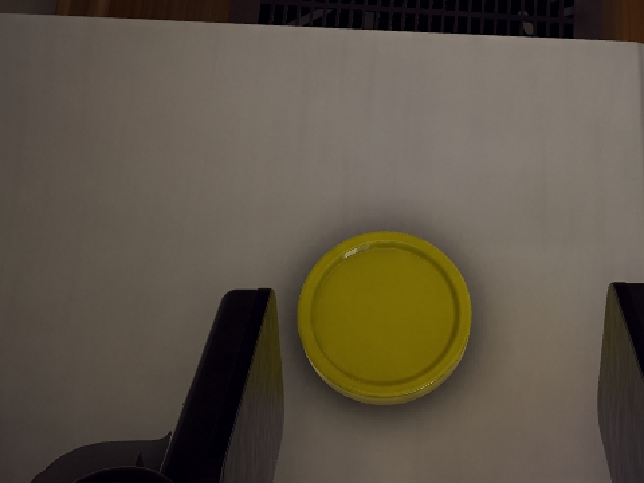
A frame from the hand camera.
- the yellow disc at [377, 341] offset left or right of the jaws (cm): 1 left
- the point at [376, 333] offset left or right of the jaws (cm): 1 left
- the point at [517, 158] left or right of hand: right
- the point at [376, 333] forward offset from the gripper tips along the approach axis (cm): 4
